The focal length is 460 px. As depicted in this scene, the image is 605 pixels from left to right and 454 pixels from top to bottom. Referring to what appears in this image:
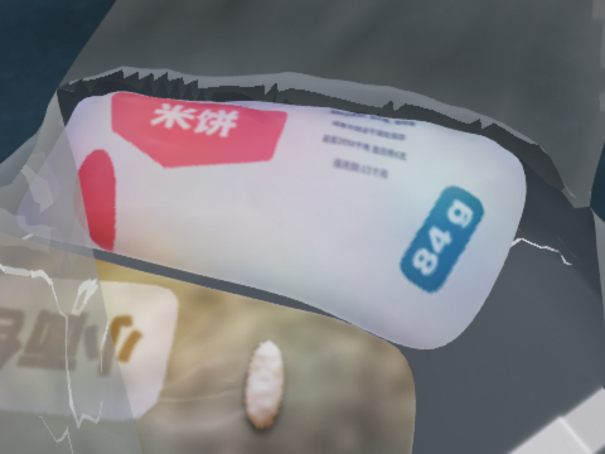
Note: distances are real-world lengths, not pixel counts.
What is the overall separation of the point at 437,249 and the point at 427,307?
0.02m

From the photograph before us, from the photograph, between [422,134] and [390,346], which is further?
[422,134]

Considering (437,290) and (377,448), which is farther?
(437,290)

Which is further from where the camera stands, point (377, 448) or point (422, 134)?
point (422, 134)

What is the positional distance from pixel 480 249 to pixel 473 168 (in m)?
0.03

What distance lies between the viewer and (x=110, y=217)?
0.512ft

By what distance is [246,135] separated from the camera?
0.515 feet

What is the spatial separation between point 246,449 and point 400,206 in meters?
0.09

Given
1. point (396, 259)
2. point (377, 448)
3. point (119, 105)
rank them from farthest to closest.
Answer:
1. point (119, 105)
2. point (396, 259)
3. point (377, 448)

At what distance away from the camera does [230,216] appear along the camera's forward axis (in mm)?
150

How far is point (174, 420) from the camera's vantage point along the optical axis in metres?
0.10

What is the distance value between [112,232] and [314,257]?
0.238ft

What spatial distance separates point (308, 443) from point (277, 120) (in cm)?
10.4

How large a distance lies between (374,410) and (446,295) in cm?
5.1

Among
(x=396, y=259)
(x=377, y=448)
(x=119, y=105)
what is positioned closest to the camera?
(x=377, y=448)

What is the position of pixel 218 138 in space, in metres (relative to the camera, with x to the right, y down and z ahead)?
(-0.029, -0.031, 0.157)

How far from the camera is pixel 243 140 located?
156 mm

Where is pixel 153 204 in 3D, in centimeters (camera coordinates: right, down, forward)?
(-5.1, -0.8, 15.3)

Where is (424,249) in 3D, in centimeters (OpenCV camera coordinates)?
(3.9, 0.7, 15.1)

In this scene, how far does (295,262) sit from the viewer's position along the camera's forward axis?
15.0 centimetres

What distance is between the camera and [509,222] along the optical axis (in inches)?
6.39

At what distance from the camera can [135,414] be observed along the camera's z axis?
0.10m

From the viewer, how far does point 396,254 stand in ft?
0.49
